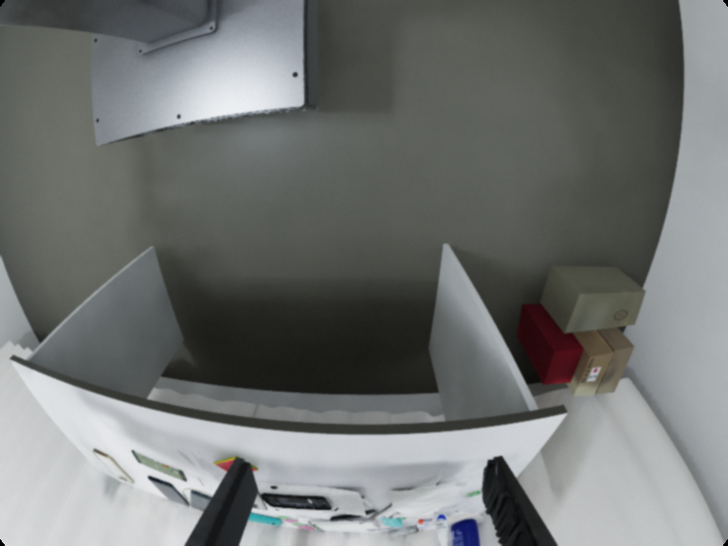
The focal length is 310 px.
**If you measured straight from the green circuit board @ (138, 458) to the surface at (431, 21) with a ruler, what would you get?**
It's about 139.4 cm.

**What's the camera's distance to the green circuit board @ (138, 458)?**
Somewhere near 48.5 cm.

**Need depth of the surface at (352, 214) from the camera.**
Approximately 100.3 cm.

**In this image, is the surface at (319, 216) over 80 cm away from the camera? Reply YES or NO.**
YES

